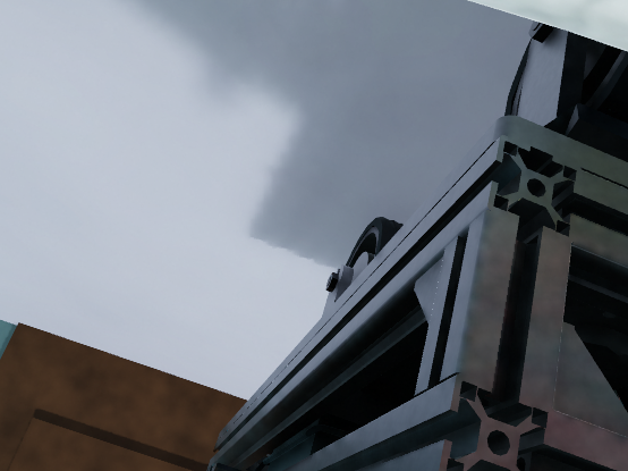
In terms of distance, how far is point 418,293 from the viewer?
0.849 feet

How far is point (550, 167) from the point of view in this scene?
237mm

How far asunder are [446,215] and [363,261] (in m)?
0.499

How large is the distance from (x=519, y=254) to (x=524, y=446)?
0.060 m

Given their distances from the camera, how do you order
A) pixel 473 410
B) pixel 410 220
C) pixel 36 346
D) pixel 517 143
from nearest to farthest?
pixel 473 410 < pixel 517 143 < pixel 410 220 < pixel 36 346

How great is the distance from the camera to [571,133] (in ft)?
1.126

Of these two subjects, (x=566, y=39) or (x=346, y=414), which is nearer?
(x=566, y=39)

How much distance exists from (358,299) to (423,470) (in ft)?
0.518

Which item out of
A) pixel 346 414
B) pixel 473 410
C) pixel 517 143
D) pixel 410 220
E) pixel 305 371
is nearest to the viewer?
pixel 473 410

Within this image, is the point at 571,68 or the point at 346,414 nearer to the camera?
the point at 571,68

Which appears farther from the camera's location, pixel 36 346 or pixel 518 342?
pixel 36 346

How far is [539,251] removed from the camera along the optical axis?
217 millimetres

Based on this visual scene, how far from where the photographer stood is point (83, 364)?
61.66 inches

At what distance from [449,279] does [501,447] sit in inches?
2.24

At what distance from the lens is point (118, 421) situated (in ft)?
5.016

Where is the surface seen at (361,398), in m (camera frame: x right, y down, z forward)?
(0.032, 0.112, 0.481)

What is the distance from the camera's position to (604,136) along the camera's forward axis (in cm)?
33.8

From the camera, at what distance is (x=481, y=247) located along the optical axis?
212 mm

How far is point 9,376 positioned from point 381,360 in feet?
4.558

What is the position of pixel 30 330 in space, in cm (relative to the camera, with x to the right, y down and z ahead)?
(-64.3, 21.6, 157.3)

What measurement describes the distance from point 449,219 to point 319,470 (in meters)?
0.117

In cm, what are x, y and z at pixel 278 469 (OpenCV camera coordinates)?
(-2.8, 18.5, 55.0)

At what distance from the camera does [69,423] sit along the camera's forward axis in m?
1.503
